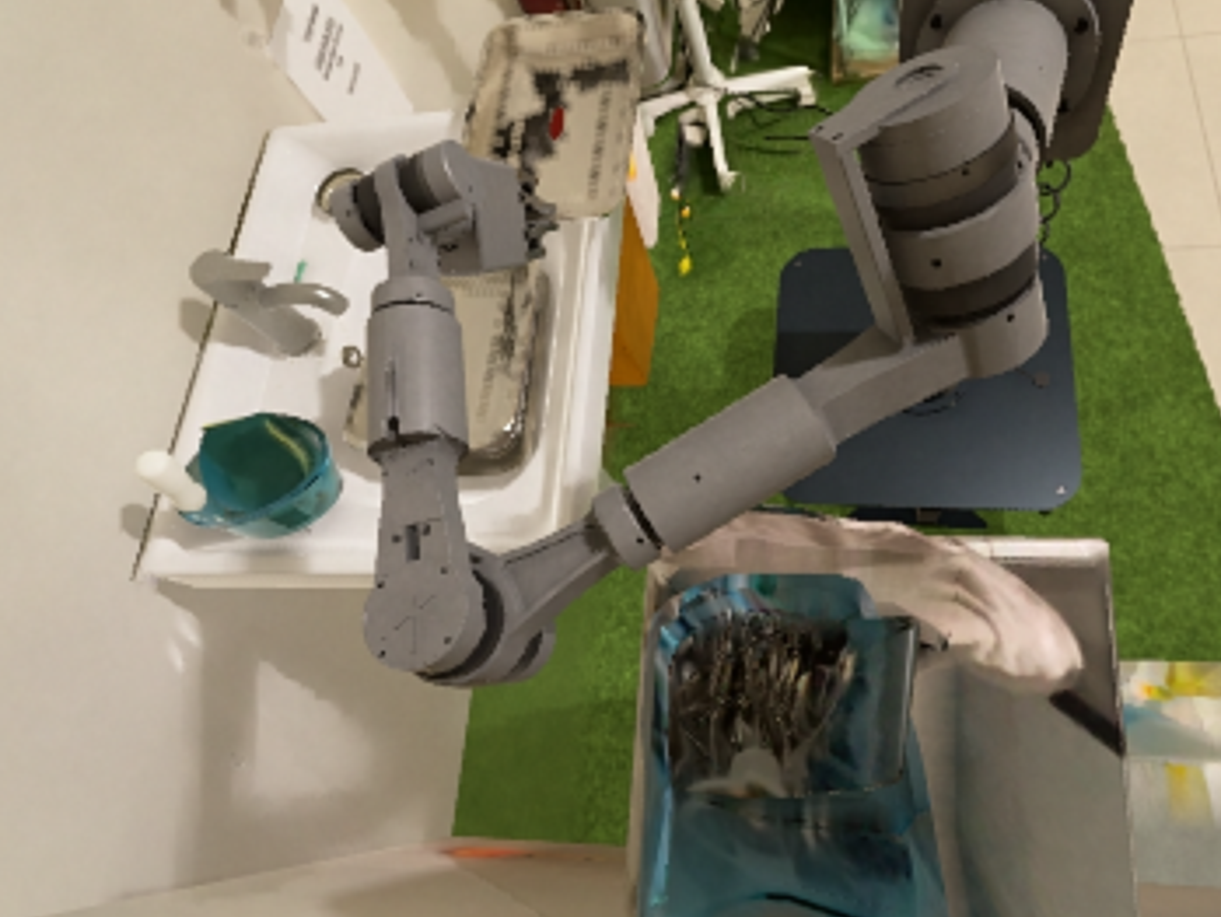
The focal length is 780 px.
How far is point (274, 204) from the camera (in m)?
1.010
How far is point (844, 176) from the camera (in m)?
0.376
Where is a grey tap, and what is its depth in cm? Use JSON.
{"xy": [260, 306], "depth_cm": 88.7}
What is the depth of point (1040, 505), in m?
1.295
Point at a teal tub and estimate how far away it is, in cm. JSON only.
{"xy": [320, 484], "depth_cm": 83.5}
